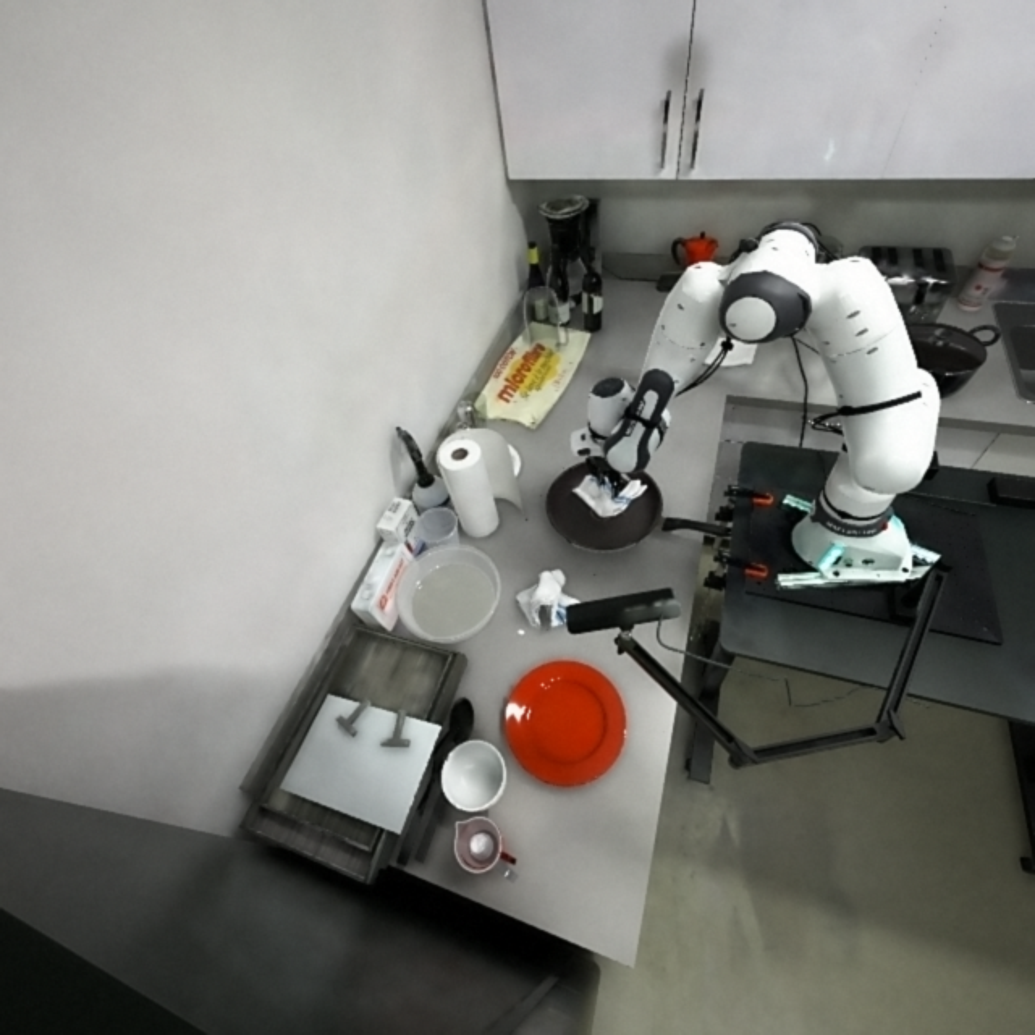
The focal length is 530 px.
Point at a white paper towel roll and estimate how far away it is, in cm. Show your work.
Pixel: (463, 453)
Edges: (448, 493), (513, 467)
Size in pixels = sqrt((513 - 448)**2 + (493 - 467)**2) = 70 px
Actual size ~ 19.0 cm
Distance from the camera = focal length * actual size / size in pixels = 530 * 19.0 / 70 = 143.9 cm
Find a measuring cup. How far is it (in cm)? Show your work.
Pixel: (463, 836)
Edges: (459, 863), (501, 845)
Size in pixels = sqrt((501 - 459)**2 + (863 - 845)**2) = 46 px
Actual size ~ 8.2 cm
Distance from the camera = focal length * actual size / size in pixels = 530 * 8.2 / 46 = 94.5 cm
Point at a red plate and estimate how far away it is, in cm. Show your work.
Pixel: (578, 735)
Edges: (565, 659), (565, 785)
Size in pixels = 785 - 659 = 126 px
Actual size ~ 25.8 cm
Distance from the camera = focal length * actual size / size in pixels = 530 * 25.8 / 126 = 108.5 cm
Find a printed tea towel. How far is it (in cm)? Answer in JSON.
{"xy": [516, 388], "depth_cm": 185.1}
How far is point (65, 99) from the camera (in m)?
0.60
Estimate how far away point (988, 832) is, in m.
1.70
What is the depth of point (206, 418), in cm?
85.3
